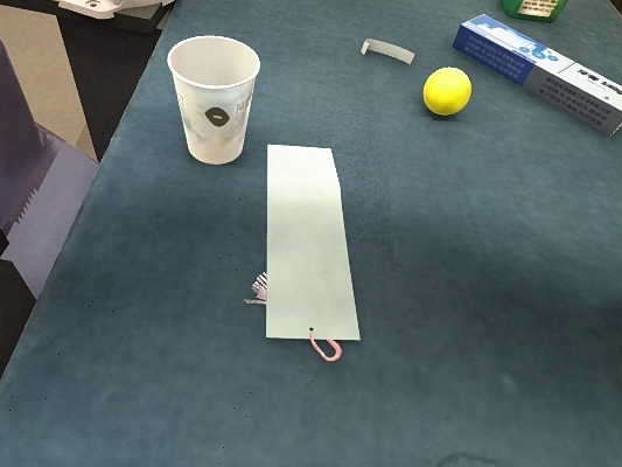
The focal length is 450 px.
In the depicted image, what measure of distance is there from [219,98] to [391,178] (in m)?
0.187

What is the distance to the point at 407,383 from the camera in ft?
1.071

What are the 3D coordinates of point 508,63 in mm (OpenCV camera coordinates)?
(251, -217, 593)

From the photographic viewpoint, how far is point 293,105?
1.653 ft

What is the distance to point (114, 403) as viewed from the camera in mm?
285

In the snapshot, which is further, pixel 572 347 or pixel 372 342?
pixel 572 347

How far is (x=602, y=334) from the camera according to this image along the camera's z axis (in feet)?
1.246

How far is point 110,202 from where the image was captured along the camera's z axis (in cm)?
38.2

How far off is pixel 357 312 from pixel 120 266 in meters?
0.187

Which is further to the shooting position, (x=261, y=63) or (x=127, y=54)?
(x=127, y=54)

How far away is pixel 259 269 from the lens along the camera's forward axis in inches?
14.38

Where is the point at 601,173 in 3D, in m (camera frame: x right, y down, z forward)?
(0.316, -0.066, 0.512)

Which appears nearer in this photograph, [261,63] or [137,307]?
[137,307]

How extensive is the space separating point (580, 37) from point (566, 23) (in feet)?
0.136

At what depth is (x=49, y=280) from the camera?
0.329m

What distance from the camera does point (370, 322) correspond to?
352mm

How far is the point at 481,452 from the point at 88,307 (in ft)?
0.946
